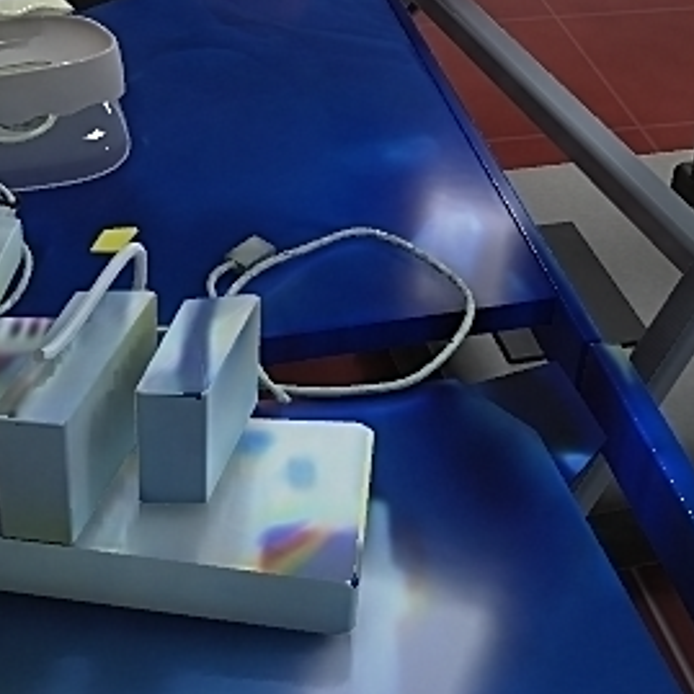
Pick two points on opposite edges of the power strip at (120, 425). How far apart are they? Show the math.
Actual size: about 13.6 cm
Edges: (97, 603), (139, 291)
Size in pixels = sqrt((139 - 97)^2 + (603 - 291)^2) = 315 px
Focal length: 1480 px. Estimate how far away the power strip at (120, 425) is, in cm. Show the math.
Distance from the camera = focal length * actual size / size in pixels = 1480 * 13.6 / 315 = 63.9 cm
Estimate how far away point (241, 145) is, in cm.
95.6
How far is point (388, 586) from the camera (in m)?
0.67
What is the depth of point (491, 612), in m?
0.66
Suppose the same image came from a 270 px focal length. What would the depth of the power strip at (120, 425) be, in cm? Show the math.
Distance from the camera = focal length * actual size / size in pixels = 270 * 13.6 / 315 = 11.7 cm
